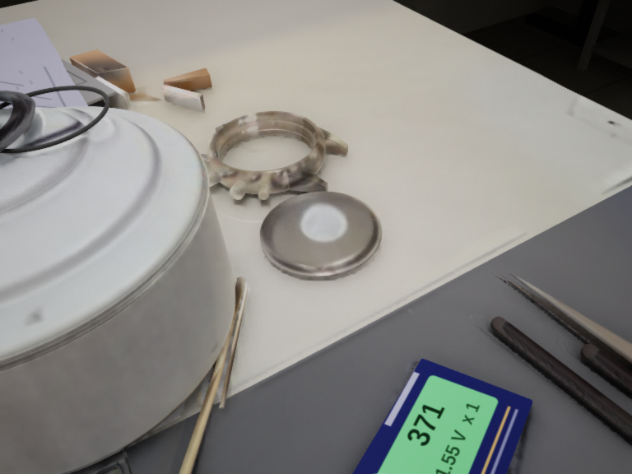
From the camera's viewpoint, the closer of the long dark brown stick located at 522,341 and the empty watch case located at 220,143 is the long dark brown stick.
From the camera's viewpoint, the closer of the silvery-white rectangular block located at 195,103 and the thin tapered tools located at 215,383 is the thin tapered tools.
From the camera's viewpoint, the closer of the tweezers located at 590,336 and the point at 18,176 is the point at 18,176.
